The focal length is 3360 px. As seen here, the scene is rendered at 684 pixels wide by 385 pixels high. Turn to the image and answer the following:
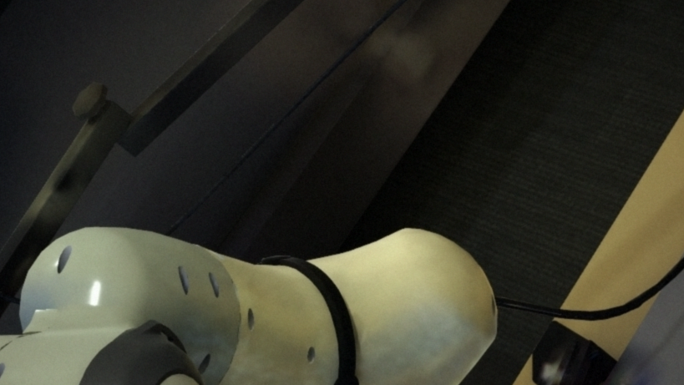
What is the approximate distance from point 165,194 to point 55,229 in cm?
138.6

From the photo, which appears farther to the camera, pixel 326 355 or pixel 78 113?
pixel 78 113

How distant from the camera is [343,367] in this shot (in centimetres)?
208.6

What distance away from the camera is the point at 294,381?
2.06 metres

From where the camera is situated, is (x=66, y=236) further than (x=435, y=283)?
No

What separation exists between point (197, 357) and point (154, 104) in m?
0.71

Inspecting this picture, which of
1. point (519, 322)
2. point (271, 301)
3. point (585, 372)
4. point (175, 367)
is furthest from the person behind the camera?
point (519, 322)

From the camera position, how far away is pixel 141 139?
2675mm

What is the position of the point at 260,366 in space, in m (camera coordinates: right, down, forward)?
(-0.049, 0.105, 2.028)

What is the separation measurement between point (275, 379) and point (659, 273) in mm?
685

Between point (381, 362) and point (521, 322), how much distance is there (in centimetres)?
198.5

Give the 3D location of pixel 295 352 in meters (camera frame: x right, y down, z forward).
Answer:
(-0.029, 0.098, 2.056)

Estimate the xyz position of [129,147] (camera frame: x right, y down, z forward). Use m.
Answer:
(-0.169, -0.036, 2.676)

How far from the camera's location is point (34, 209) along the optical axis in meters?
2.65

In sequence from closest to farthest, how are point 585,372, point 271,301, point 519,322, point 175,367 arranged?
1. point 175,367
2. point 271,301
3. point 585,372
4. point 519,322

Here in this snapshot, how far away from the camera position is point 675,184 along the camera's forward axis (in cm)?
271.5

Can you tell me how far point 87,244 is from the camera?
76.84 inches

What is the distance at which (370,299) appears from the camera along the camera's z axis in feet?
6.93

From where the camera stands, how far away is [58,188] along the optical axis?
8.670ft

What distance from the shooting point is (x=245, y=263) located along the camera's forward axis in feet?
6.81

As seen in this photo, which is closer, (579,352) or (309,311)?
(309,311)

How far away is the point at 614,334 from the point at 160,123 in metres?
0.40

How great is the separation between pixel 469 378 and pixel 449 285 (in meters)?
1.97
